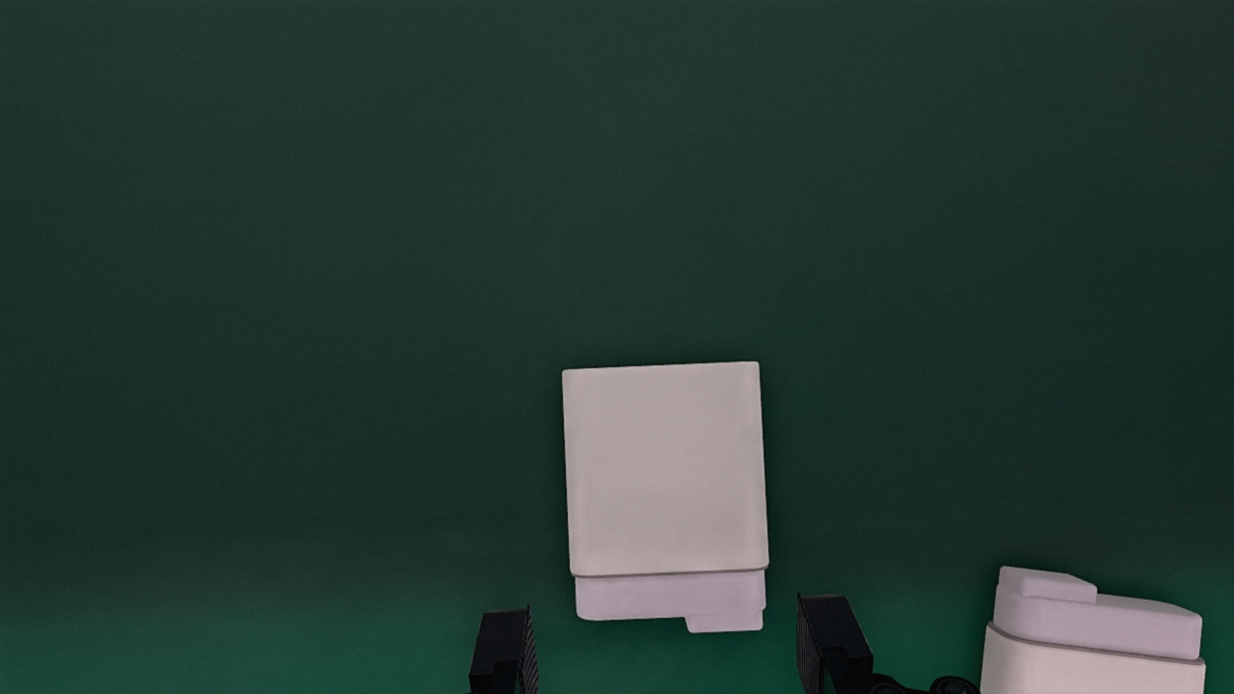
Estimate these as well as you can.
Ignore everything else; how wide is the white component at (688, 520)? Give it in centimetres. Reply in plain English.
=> It's about 3.9 cm across.
